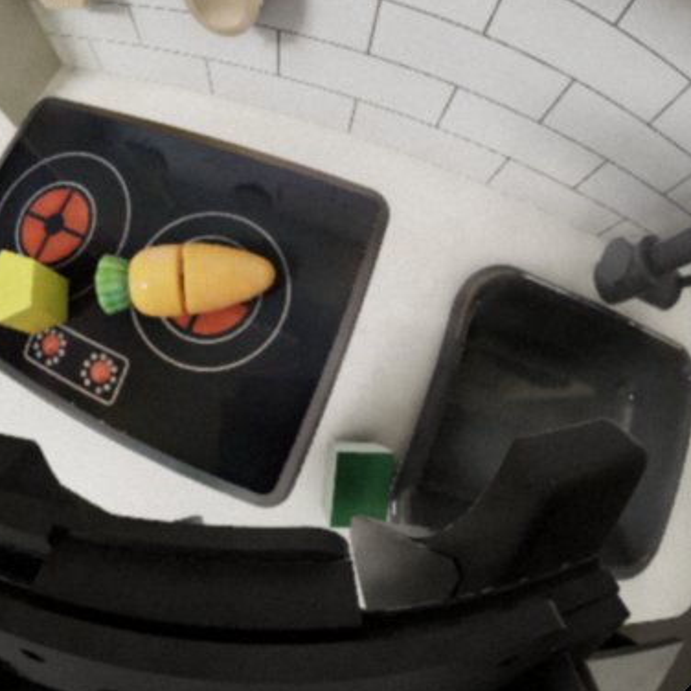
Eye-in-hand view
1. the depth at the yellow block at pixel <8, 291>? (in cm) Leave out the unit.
15.9
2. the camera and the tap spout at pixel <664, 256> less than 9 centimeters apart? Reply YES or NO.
NO
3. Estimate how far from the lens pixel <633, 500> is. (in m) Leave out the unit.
0.279
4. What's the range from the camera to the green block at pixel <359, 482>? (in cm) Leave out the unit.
18.3
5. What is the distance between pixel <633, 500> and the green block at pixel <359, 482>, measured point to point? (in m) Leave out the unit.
0.264
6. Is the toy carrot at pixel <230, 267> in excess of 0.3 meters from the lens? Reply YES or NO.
NO
